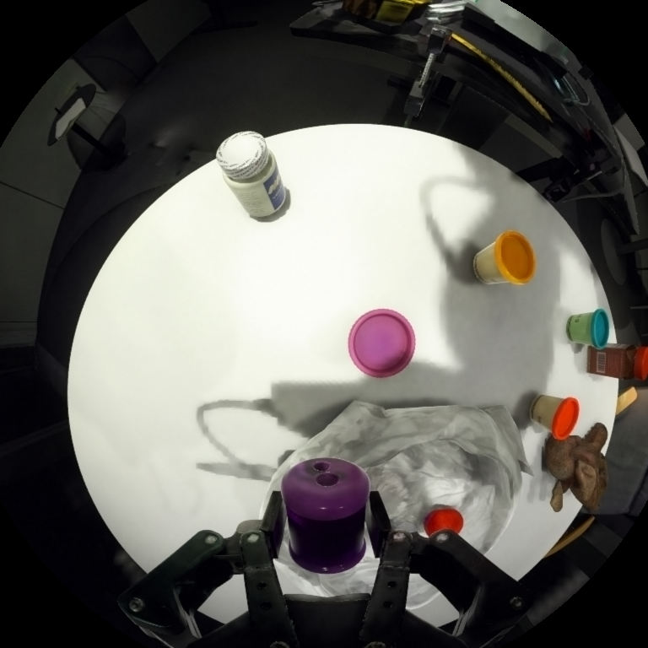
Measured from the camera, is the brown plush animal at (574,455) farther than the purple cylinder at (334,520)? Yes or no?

Yes.

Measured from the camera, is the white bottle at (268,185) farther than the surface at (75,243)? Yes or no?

No.

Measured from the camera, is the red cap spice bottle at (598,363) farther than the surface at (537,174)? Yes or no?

No.

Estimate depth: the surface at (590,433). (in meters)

About 0.226 meters.

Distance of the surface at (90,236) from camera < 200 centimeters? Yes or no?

Yes.

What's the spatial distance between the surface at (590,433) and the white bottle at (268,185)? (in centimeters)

About 57.8 centimeters.

